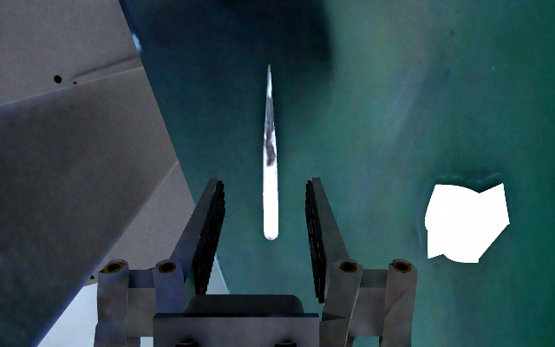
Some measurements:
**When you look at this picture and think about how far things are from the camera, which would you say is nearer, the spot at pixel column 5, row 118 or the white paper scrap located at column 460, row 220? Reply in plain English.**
The spot at pixel column 5, row 118 is closest.

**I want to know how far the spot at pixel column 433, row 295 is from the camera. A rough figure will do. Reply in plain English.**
Looks like 13 inches.

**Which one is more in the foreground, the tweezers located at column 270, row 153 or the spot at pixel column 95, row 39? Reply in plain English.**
The tweezers located at column 270, row 153 is closer to the camera.

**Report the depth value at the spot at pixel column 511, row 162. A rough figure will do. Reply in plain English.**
It's roughly 11 inches from the lens.

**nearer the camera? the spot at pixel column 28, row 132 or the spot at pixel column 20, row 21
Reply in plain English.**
The spot at pixel column 28, row 132 is nearer.

